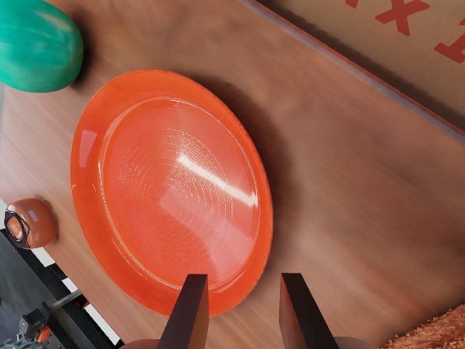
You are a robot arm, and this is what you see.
Q1. what's the in-plane offset to the red plate located at (133,197) from the tool tip's line
A rough figure will do.
A1. Left 10 cm / up 1 cm.

Q2. Say the move that gets the fingers lined up with the green plushy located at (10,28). A rough figure will do.
A2. Left 15 cm / up 13 cm.

Q3. Calculate the end-effector-frame translation, excluding approach, that aligns the gripper with the point at (179,58). A rough figure will do.
A3. Left 4 cm / up 12 cm.

Q4. In the wrist view, how should the gripper be shifted to sit in line with the point at (453,184)? A rough figure will do.
A4. Right 10 cm / up 4 cm.

Q5. How far do I shift left or right to line up with the point at (137,270)? A rough figure will do.
A5. Left 10 cm.

Q6. How far forward, along the gripper's axis, is the green plushy from the tips of the jaws? A rough figure will do.
A6. Roughly 9 cm.

